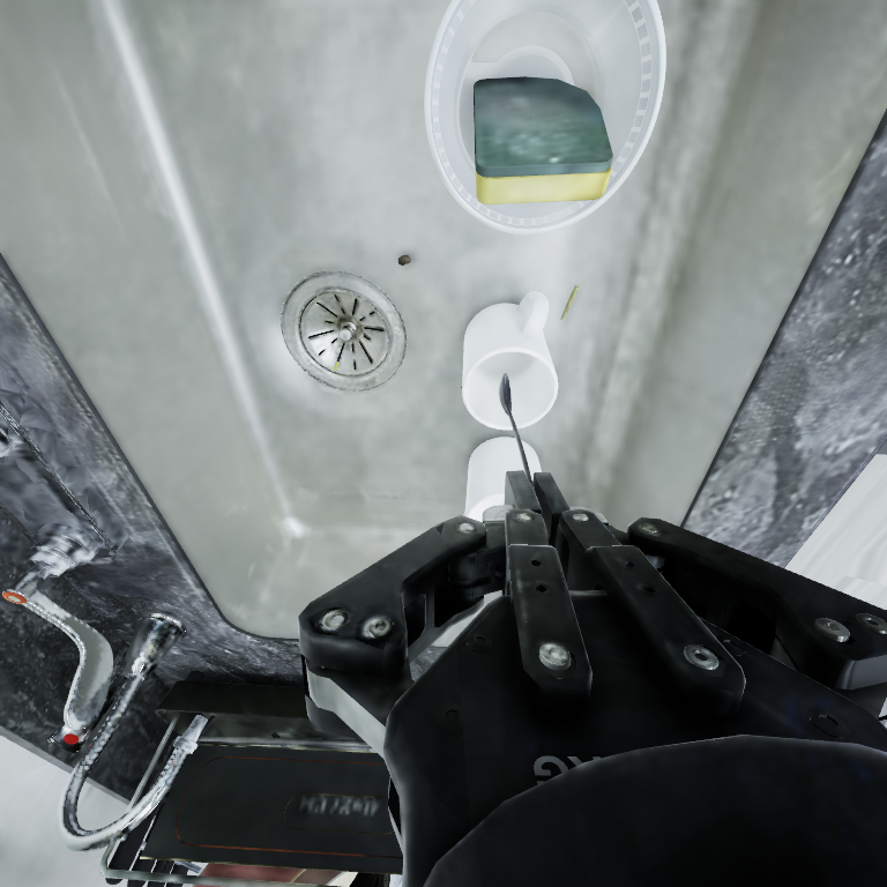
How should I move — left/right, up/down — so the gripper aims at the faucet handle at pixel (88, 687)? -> Left by 29.5 cm / down by 19.1 cm
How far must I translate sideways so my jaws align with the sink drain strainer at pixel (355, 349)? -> Left by 12.6 cm
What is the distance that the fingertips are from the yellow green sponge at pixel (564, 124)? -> 20.7 cm
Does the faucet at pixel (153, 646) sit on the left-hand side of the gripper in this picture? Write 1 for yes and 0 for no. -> 1
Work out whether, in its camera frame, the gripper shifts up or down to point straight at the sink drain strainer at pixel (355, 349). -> Up
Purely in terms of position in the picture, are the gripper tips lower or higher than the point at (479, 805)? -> Higher
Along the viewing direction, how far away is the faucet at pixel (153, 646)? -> 38.6 cm
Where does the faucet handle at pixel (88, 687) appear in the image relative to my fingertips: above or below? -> Below
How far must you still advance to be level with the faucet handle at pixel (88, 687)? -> 6.9 cm
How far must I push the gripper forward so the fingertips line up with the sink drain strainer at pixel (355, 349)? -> 25.5 cm
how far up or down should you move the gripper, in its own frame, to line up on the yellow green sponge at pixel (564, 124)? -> Up by 16.8 cm
